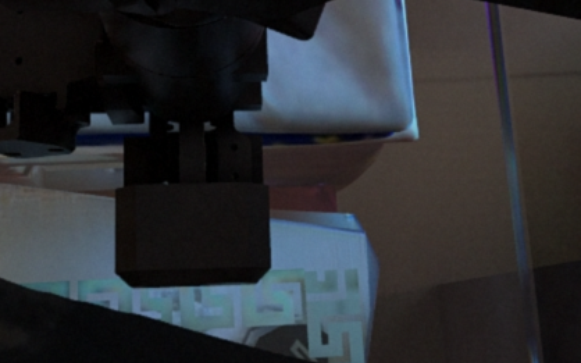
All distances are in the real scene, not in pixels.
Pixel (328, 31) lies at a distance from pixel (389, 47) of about 36 mm.
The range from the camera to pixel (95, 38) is 297 mm.
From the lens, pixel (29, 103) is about 293 mm away.
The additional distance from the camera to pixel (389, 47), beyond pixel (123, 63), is 187 mm.
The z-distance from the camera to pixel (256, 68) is 284 mm.
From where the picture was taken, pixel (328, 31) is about 467 mm away.
